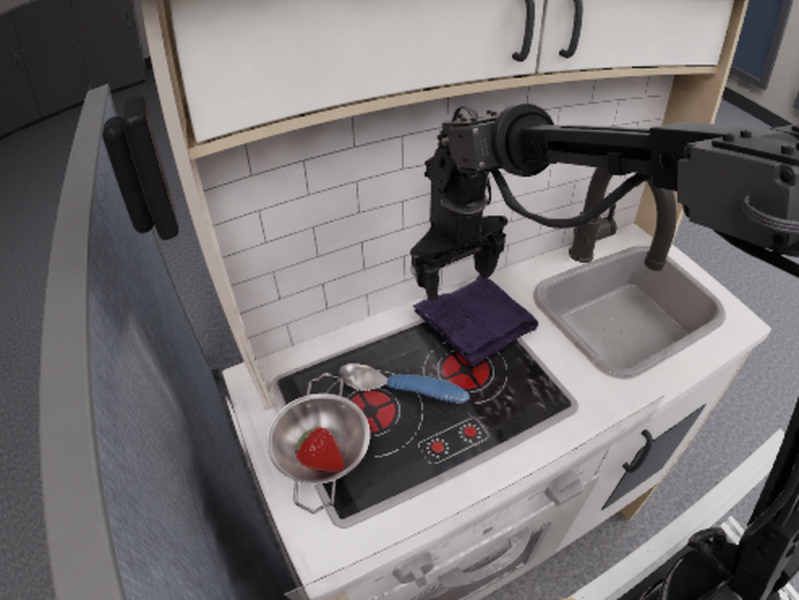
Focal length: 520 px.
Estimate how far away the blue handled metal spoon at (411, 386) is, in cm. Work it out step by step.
Real size ≈ 14.0 cm
Opposite edges: (339, 373), (469, 397)
Size in the image = √((469 − 339)² + (397 − 373)²) = 132 px
Depth = focal length × real size ÷ size in the image = 520 × 14.0 ÷ 132 = 55.2 cm
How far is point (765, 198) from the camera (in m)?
0.144
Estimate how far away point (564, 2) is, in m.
0.385
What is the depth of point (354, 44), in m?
0.326
